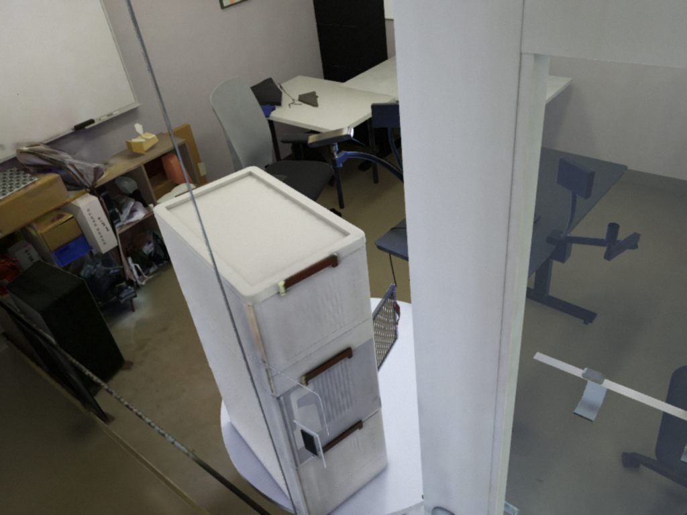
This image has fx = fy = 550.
Along the camera's viewing axis, the office chair seen at (x=312, y=183) is 3.4 m out.
Along the camera's viewing axis, the surface at (x=274, y=398) is 1.2 m out.
Along the camera's viewing axis, the surface at (x=248, y=196) is 1.3 m out.
Along the camera's viewing axis, the surface at (x=51, y=342) is 2.5 m out.
Along the camera's viewing axis, the surface at (x=388, y=381) is 1.9 m out.
Along the camera's viewing axis, the surface at (x=195, y=450) is 2.6 m out.
The surface at (x=493, y=9) lies at roughly 0.5 m from the camera.
